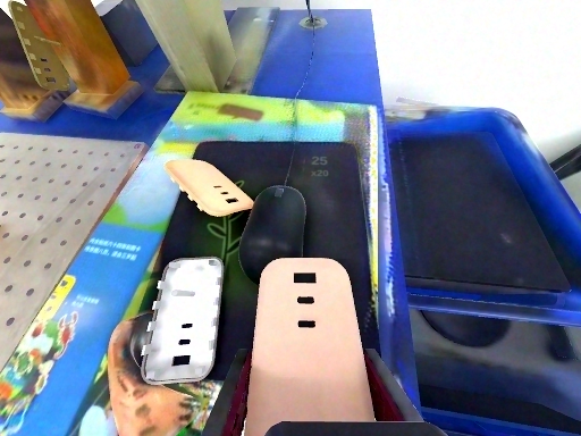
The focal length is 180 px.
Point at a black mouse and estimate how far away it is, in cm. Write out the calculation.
Position in the image: (277, 232)
Endpoints: (243, 233), (302, 238)
Span in the image = √((302 − 243)² + (238 − 233)²) = 59 px
Actual span ≈ 5.0 cm
Depth = focal length × actual span / span in the image = 180 × 5.0 / 59 = 15.3 cm
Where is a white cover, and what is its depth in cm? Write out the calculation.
Position in the image: (188, 298)
Endpoints: (153, 317), (218, 324)
Span in the image = √((218 − 153)² + (324 − 317)²) = 65 px
Actual span ≈ 5.5 cm
Depth = focal length × actual span / span in the image = 180 × 5.5 / 65 = 15.2 cm
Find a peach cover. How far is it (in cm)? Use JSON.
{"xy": [309, 384], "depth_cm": 7.5}
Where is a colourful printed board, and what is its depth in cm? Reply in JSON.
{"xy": [95, 302], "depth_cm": 15.8}
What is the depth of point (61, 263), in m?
0.176
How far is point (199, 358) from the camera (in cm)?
13.5
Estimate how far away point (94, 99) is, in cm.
28.2
